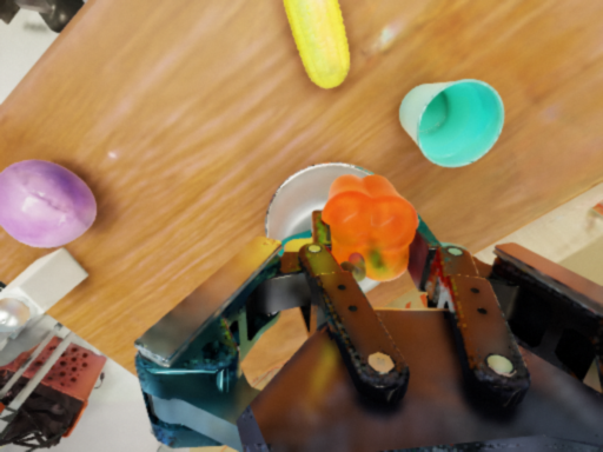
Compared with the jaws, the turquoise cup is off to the right.
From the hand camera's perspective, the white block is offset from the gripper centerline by 4 inches down.
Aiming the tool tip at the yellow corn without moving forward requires 1 inch left and 4 inches up.
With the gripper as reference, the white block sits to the left.
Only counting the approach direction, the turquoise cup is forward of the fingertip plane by 3 inches.
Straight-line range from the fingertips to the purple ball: 9 inches.
